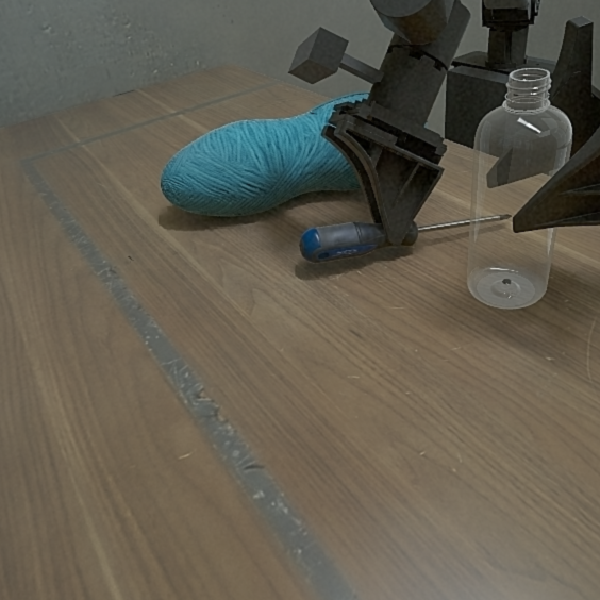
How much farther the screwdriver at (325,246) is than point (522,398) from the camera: 123 mm.
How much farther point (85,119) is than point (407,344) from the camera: 580 mm.
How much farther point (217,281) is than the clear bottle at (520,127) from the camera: 193 mm.
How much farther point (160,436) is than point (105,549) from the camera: 64 mm.
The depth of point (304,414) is 394 mm.
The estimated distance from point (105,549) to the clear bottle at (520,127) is 363 mm.
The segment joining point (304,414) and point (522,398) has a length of 151 mm.
